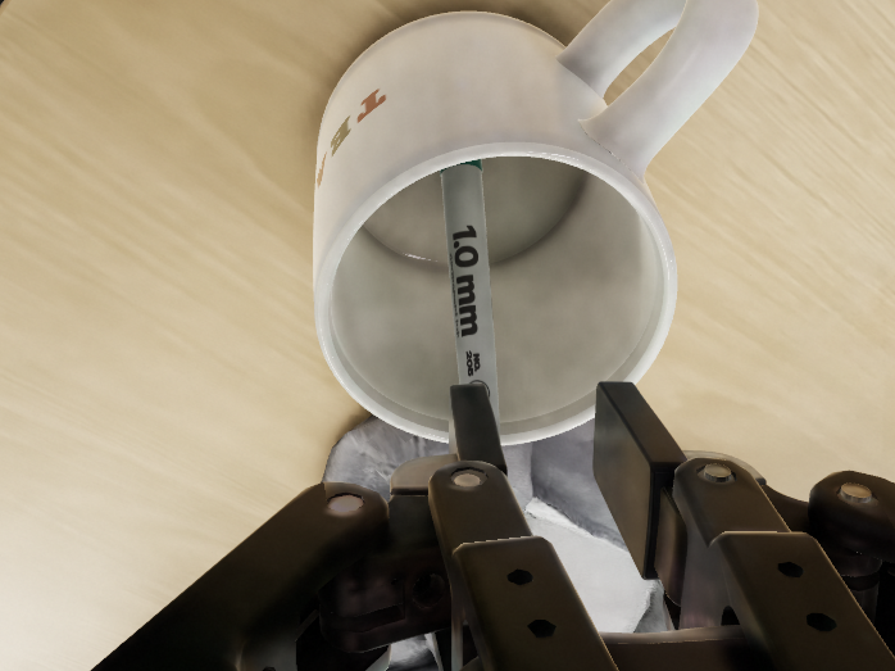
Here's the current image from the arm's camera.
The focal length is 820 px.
Right now, the grey pen @ (482, 367) is 47 mm from the gripper tips.
